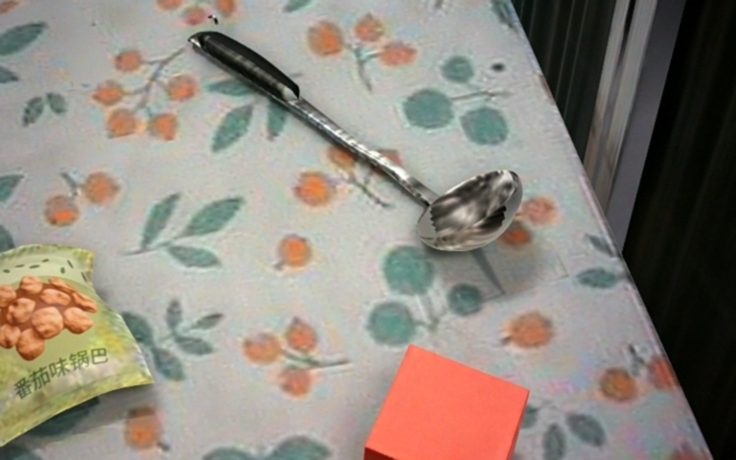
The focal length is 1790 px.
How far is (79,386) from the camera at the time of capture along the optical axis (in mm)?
1026

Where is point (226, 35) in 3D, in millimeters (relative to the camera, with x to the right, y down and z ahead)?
(-93, -128, 1186)

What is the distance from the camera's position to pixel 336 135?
1.144 meters

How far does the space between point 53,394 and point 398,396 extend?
20.2cm

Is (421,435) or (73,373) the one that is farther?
(73,373)

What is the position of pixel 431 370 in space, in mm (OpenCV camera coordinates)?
(35, 77, 985)

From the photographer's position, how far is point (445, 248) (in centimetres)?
108.0

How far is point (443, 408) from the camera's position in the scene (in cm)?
97.2

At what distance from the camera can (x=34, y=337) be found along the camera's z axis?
102.7 centimetres

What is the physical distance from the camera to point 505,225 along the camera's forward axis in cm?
107.8

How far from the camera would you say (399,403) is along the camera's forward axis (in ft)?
3.189

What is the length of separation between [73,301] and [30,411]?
0.068 meters

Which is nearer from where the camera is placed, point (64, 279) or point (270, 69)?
point (64, 279)

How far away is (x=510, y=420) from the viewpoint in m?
0.970

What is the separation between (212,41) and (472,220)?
0.699 ft

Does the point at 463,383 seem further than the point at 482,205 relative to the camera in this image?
No

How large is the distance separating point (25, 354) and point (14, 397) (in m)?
0.025
